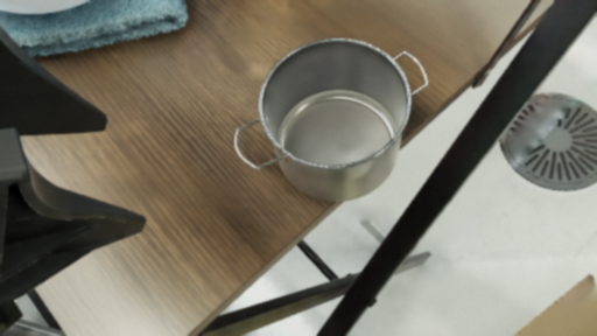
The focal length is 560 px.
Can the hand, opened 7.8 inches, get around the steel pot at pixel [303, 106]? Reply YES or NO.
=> YES
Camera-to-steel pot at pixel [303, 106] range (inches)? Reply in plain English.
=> Maybe 16.6 inches.
